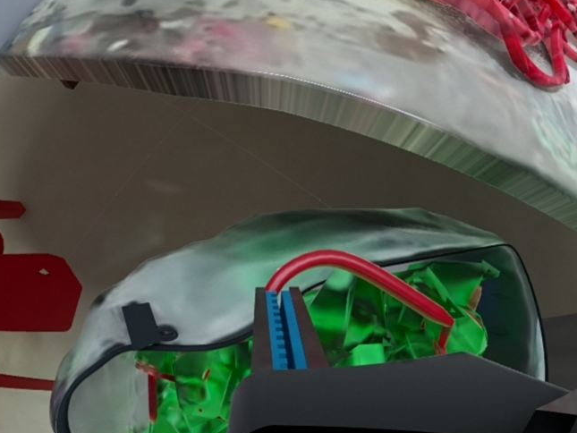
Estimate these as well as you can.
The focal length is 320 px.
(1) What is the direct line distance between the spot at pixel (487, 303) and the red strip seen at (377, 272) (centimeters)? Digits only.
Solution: 26.7
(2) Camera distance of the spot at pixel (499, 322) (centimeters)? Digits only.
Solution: 27.7
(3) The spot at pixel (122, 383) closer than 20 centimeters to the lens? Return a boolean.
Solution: false
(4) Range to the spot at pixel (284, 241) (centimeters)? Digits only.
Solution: 26.0
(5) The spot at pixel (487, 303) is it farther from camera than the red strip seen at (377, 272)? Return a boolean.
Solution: true
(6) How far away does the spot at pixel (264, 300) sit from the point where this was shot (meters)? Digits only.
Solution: 0.105
